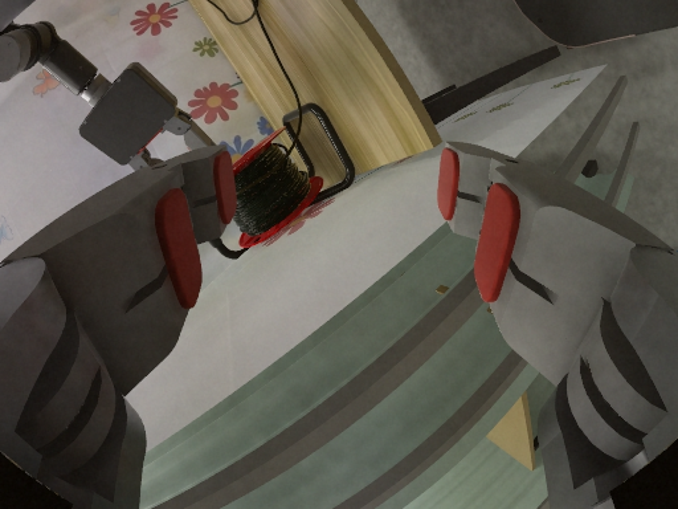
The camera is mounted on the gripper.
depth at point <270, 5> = 38.6 centimeters
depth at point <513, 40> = 65.1 centimeters
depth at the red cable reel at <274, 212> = 54.8 centimeters
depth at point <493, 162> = 8.7 centimeters
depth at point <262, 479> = 17.5 centimeters
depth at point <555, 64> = 59.0 centimeters
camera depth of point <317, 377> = 57.1 centimeters
